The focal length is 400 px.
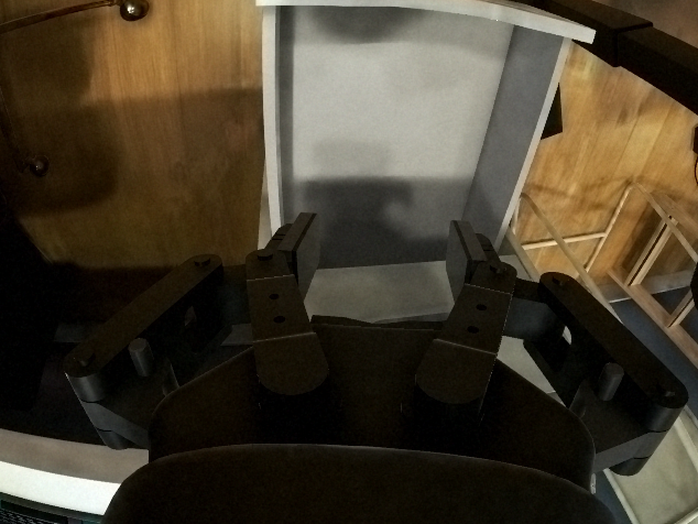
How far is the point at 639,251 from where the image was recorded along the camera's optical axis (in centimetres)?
138.5

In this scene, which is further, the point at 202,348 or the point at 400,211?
the point at 400,211

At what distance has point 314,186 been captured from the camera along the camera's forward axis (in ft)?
1.88

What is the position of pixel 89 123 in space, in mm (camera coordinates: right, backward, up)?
(-616, -762, 304)

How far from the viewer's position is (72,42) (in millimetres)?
622

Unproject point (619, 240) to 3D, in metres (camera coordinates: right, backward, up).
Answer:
(1.051, -1.307, 0.070)

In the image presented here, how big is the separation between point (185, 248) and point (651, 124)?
1.45 metres

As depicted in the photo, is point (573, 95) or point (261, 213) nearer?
point (261, 213)

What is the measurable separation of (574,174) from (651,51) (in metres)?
0.79

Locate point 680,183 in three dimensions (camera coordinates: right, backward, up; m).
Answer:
(1.263, -1.130, 0.285)

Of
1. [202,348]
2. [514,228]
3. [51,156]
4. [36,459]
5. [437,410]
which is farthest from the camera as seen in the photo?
[514,228]

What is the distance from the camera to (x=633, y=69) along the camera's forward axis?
0.38 metres

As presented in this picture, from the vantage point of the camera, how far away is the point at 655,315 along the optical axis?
4.034 feet

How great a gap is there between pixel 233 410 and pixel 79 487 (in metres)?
0.37

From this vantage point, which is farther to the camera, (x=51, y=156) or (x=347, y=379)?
(x=51, y=156)

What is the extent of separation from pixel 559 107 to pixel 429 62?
0.45 meters

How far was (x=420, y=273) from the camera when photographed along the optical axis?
480 millimetres

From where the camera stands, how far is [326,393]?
65mm

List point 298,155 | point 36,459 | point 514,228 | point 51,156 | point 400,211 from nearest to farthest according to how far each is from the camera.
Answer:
1. point 36,459
2. point 298,155
3. point 400,211
4. point 51,156
5. point 514,228

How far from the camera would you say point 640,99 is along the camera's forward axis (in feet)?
2.85

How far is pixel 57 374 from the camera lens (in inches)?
42.24

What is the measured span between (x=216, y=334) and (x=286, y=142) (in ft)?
1.45

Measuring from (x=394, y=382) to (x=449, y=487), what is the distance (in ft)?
0.15
